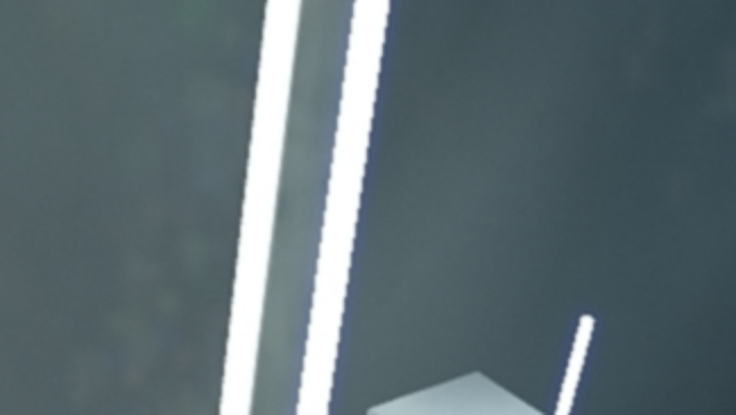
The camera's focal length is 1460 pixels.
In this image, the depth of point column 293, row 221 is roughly 116 cm.
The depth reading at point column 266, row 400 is 123 cm.
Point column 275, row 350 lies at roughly 121 cm from the camera.
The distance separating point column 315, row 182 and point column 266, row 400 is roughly 20 cm.
